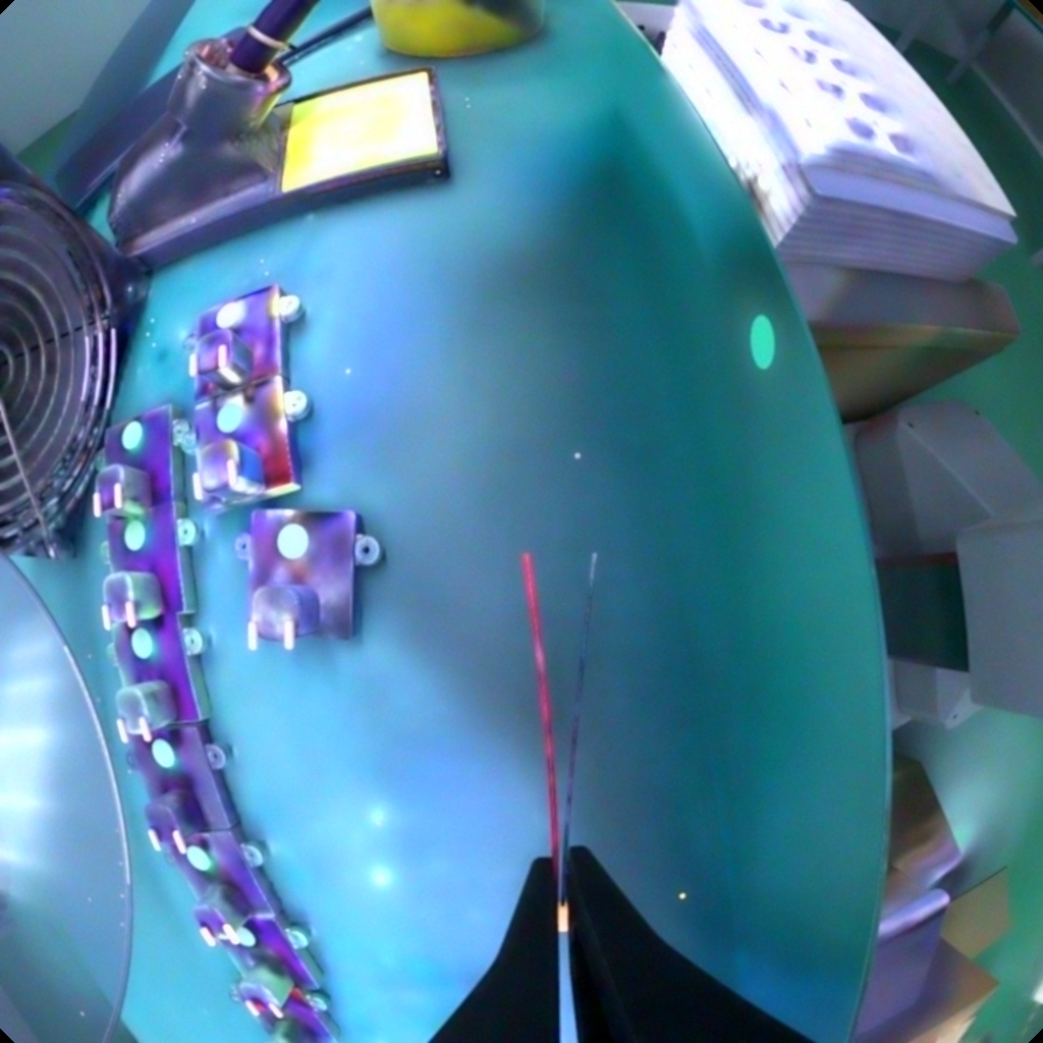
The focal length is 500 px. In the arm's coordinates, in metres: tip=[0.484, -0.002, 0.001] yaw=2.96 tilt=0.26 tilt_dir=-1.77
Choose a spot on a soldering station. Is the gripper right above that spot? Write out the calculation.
Soldering station: at (158, 205)
Where the gripper would land: (543, 765)
Offset right in the image ≈ -0.155 m
Offset up in the image ≈ 0.199 m
Image right, in the arm's axes = (cos(yaw), sin(yaw)) = (cos(2.96), sin(2.96)) = (-0.984, 0.181)
Image up, in the arm's axes = (-sin(yaw), cos(yaw)) = (-0.181, -0.984)
Move = offset right × image right + offset up × image up = -0.155 × (-0.984, 0.181) + 0.199 × (-0.181, -0.984) = (0.117, -0.224) m
Target = tip + move = (0.484, -0.002) + (0.117, -0.224) = (0.601, -0.226) m
Distance to move = √(0.117² + (-0.224)²) = 0.253 m
Lined up (within 0.02 m)? 0.253 ≥ 0.02, so no
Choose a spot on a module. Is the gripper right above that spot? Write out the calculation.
Module: at (299, 596)
Where the gripper would land: (543, 765)
Offset right in the image ≈ -0.065 m
Offset up in the image ≈ 0.050 m
Image right, in the arm's axes = (cos(yaw), sin(yaw)) = (cos(2.96), sin(2.96)) = (-0.984, 0.181)
Image up, in the arm's axes = (-sin(yaw), cos(yaw)) = (-0.181, -0.984)
Move = offset right × image right + offset up × image up = -0.065 × (-0.984, 0.181) + 0.050 × (-0.181, -0.984) = (0.055, -0.061) m
Target = tip + move = (0.484, -0.002) + (0.055, -0.061) = (0.539, -0.063) m
Distance to move = √(0.055² + (-0.061)²) = 0.082 m
Lined up (within 0.02 m)? 0.082 ≥ 0.02, so no
